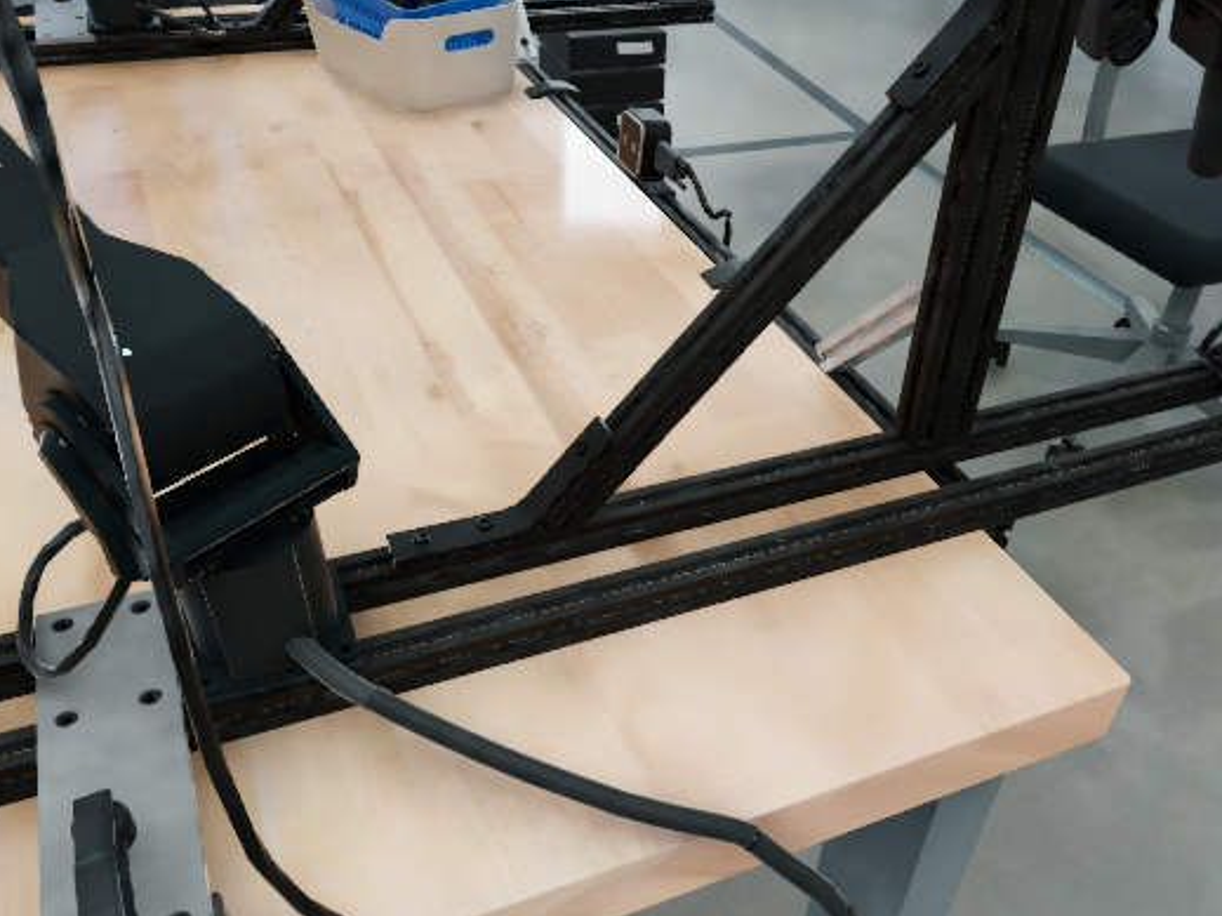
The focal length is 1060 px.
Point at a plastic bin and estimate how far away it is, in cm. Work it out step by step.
Position in the image: (424, 74)
Edges: (313, 36), (515, 59)
Apparent size = sqrt((515 - 313)^2 + (59 - 36)^2) = 203 px
Physical size: about 19.9 cm
Depth = focal length * physical size / apparent size = 1060 * 19.9 / 203 = 103.9 cm
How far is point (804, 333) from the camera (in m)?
0.720
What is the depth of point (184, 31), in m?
1.060
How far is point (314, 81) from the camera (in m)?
1.033
